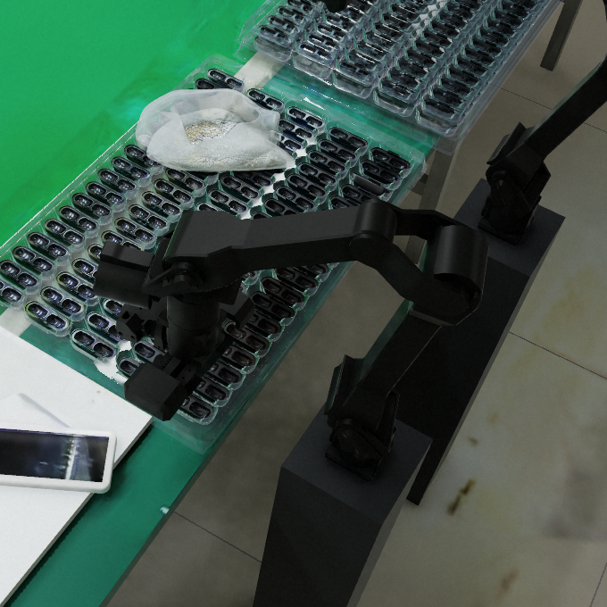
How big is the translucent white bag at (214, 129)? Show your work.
Actual span ≈ 20.9 cm
Opposite edges: (135, 132), (278, 128)
Span in pixels = √((278 − 135)² + (132 − 128)²) = 143 px
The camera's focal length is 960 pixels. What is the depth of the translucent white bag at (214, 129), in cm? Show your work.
Depth = focal length × actual span / span in pixels = 960 × 20.9 / 143 = 140.3 cm
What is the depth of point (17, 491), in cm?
111.6
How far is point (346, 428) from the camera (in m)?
1.073
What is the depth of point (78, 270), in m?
1.299
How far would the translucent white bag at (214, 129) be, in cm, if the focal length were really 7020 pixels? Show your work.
Depth = focal length × actual span / span in pixels = 7020 × 20.9 / 143 = 1026.0 cm
